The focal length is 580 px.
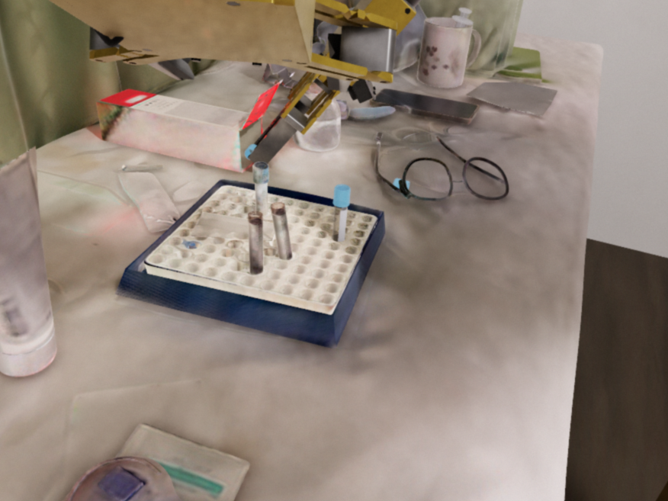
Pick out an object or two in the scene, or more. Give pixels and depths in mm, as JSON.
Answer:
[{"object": "patterned mug", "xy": [441, 43], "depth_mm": 977}, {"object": "plastic wrapper", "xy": [132, 184], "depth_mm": 619}, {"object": "black phone", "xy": [456, 114], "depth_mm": 878}, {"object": "dark blue tray", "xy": [173, 295], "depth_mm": 460}, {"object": "cream tube", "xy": [11, 313], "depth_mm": 362}]

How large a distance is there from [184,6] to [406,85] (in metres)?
0.876

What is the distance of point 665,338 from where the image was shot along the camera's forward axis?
1535mm

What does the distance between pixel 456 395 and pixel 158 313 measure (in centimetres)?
23.7

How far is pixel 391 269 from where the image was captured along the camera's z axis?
0.531m

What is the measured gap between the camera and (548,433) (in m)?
0.384

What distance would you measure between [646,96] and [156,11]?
181.7 centimetres

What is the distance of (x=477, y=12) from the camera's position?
1055mm

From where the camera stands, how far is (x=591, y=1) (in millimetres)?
1622

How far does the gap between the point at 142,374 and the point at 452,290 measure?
0.266 meters

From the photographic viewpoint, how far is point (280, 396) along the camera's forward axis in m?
0.394

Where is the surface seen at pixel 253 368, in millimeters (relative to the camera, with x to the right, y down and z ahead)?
(-58, 85, 414)

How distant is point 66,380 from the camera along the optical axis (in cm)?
39.3

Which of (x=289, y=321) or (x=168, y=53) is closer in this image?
(x=168, y=53)

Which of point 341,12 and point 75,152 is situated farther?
point 75,152

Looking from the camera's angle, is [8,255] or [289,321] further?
[289,321]

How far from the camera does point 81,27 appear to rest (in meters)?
0.713

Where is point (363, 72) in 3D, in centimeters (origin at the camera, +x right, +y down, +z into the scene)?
(1.5, -9.2, 29.8)
